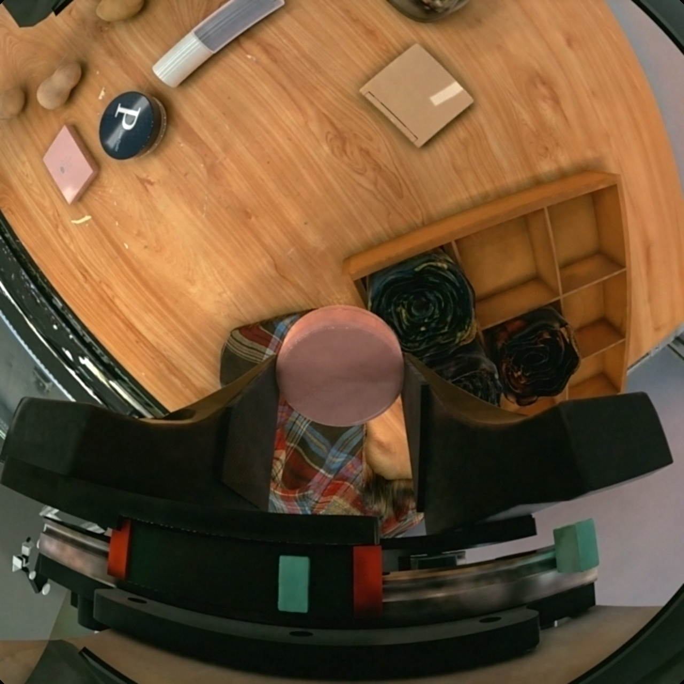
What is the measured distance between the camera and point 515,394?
0.908ft

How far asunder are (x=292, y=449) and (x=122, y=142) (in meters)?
0.362

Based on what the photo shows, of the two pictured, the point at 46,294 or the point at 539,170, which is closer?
the point at 539,170

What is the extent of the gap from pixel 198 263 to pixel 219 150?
10.9 cm

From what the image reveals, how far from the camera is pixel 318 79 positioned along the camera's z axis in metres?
0.208

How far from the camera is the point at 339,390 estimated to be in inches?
5.54

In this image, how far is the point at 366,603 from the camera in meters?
0.024

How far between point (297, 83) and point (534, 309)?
276 millimetres

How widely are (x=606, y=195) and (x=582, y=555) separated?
1.058 ft

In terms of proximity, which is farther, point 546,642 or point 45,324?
point 45,324

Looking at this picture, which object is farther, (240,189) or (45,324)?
(45,324)

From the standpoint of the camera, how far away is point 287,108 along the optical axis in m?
0.222

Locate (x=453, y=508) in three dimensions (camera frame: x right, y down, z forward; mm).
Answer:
(30, 45, 78)

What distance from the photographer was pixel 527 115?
8.26 inches

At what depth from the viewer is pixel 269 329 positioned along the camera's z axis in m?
0.306

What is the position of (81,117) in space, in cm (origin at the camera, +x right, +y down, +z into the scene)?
(-26.7, -22.9, 20.8)

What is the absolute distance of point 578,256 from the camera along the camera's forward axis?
0.267 m

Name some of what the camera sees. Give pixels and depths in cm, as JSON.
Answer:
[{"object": "pink round compact", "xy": [366, 362], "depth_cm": 13.3}, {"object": "pink flat case", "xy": [78, 173], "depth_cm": 22.9}, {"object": "beige square case", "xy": [414, 89], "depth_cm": 20.1}]
